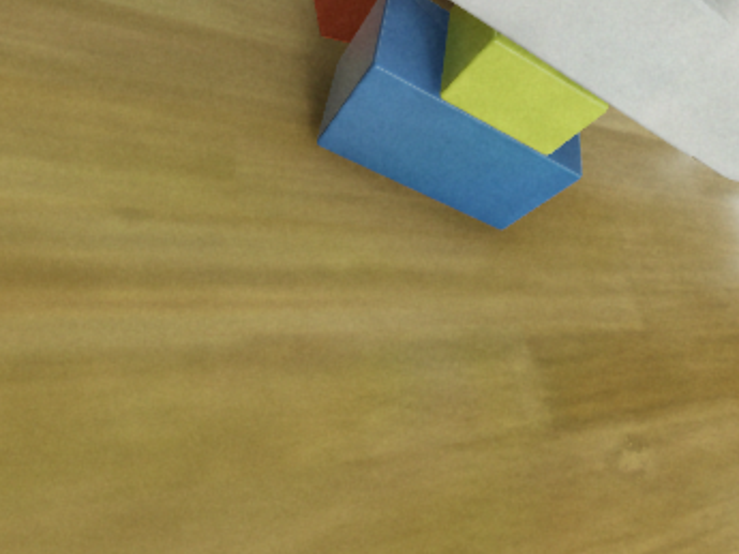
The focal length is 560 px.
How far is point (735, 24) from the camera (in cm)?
10.0
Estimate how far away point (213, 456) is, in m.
0.102
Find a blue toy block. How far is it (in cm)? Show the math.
Pixel: (438, 129)
Edge pixels: (342, 54), (582, 166)
Span in the image = √((582 − 342)² + (166 − 54)²) = 265 px
True span ≈ 6.7 cm
Distance from the camera = focal length × true span / span in the image = 560 × 6.7 / 265 = 14.2 cm
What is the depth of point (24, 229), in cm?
10.1
